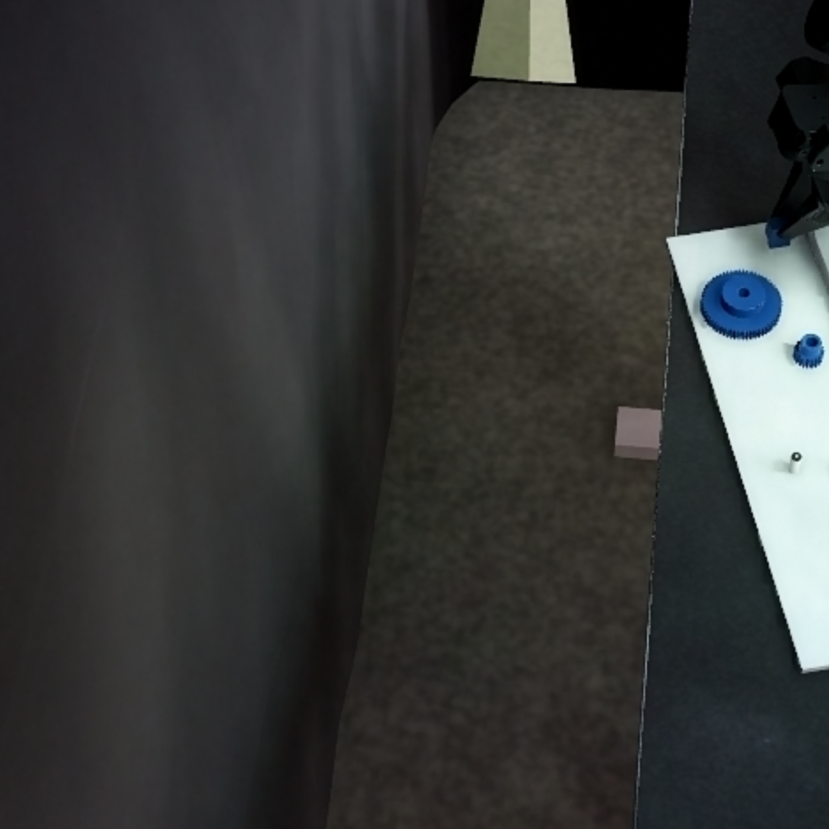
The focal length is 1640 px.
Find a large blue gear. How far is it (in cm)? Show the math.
Position in the image: (736, 313)
Opposite edges: (701, 296), (781, 312)
Apparent size = sqrt((781 - 701)^2 + (312 - 296)^2) = 82 px
True size ≈ 6.2 cm
Distance from the camera = focal length * true size / apparent size = 1640 * 6.2 / 82 = 124.0 cm
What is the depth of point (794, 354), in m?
1.240
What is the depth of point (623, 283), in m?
2.394
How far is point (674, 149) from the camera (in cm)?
253.6
